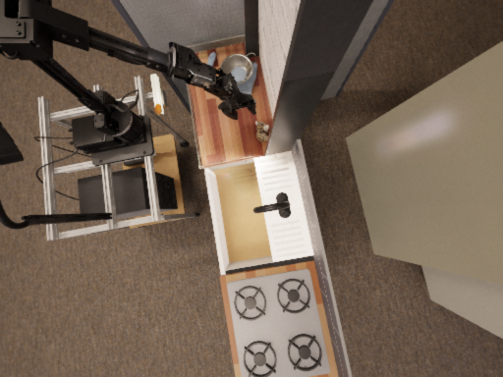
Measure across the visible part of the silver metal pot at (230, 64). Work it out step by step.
Actual size ≈ 8.5 cm
Edge pixels: (229, 55), (251, 73)
Size in pixels = √((251 - 229)² + (73 - 55)²) = 28 px
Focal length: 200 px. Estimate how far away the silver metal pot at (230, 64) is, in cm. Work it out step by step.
Distance = focal length × actual size / size in pixels = 200 × 8.5 / 28 = 60.7 cm
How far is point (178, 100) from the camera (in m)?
1.205
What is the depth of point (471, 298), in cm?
76.6
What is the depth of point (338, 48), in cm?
21.8
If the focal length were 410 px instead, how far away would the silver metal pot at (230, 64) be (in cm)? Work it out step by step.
Distance = focal length × actual size / size in pixels = 410 × 8.5 / 28 = 124.5 cm
